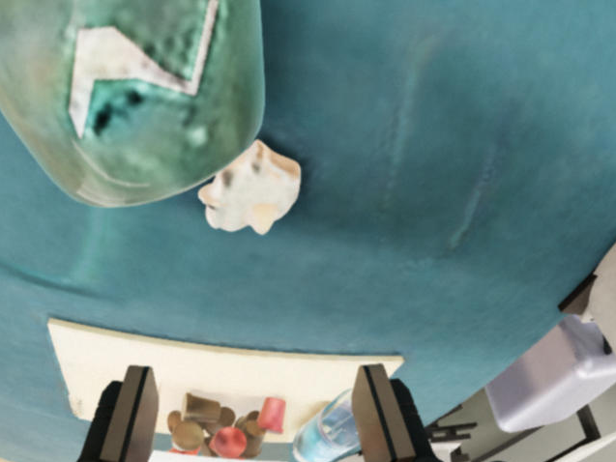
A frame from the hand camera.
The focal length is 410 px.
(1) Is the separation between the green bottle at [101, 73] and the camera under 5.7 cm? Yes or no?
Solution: No
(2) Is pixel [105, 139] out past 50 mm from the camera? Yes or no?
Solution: Yes
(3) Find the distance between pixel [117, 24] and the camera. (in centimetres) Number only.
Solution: 7.1
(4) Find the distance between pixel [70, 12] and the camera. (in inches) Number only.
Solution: 2.6
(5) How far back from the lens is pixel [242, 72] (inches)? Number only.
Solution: 3.9
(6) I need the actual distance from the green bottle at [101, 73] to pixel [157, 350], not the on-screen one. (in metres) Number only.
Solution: 0.256
